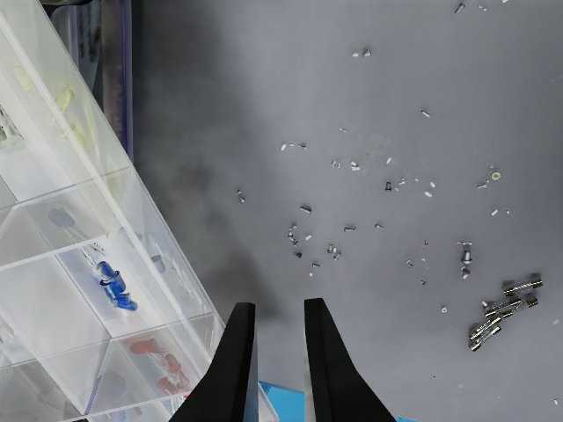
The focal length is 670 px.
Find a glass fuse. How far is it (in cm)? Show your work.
Position in the image: (537, 282)
Edges: (502, 292), (541, 280)
Apparent size = √((541 - 502)² + (292 - 280)²) = 41 px
Physical size ≈ 2.0 cm
Depth = focal length · physical size / apparent size = 670 · 2.0 / 41 = 32.7 cm
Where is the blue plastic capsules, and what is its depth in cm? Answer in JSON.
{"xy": [112, 290], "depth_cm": 24.0}
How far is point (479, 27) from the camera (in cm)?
26.8
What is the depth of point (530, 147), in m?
0.300
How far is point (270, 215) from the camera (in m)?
0.320
